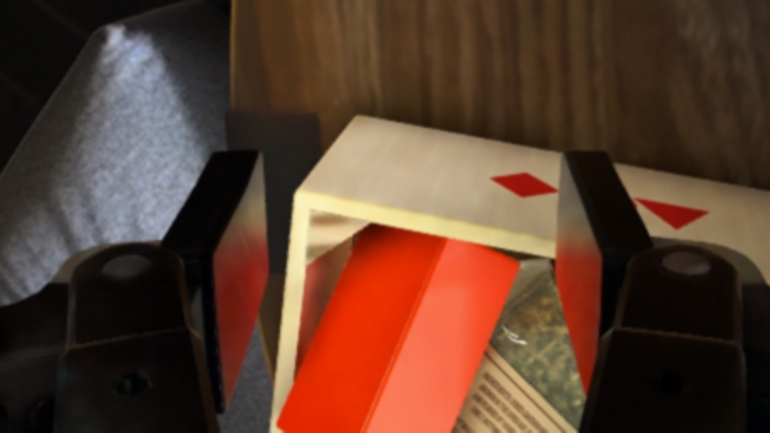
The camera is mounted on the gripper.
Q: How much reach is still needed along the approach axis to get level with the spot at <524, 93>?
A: 125 mm
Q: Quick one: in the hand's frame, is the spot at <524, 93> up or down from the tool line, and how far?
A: 21 mm down
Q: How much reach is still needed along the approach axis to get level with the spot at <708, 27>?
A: 118 mm
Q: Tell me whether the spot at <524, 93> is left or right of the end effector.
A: right
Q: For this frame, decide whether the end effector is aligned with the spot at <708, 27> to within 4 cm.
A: no
